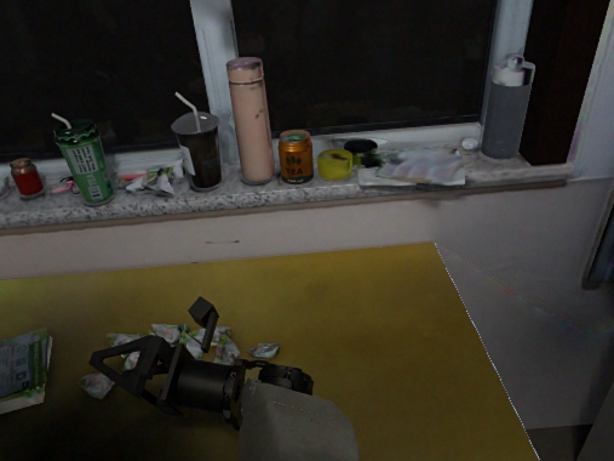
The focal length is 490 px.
> Depth reading at the crumpled paper seen at 91,383 in centimeters? No need to be exact. Leave out the unit.
79
> Camera-to-dark drink container seen at 208,175 range in centimeters? No need to be exact. Leave out the unit.
96
> For my depth test, please say which of the spot at 351,386 and the spot at 429,90 is the farther object.
spot at 429,90
> Which one is closer to the lens, the tall beige cylinder seen at 250,157 or the spot at 435,343, in this image?
spot at 435,343
> Give me the depth of the orange tea can seen at 293,155. In centimeters, please. No need to be exact. Leave out the unit.
93
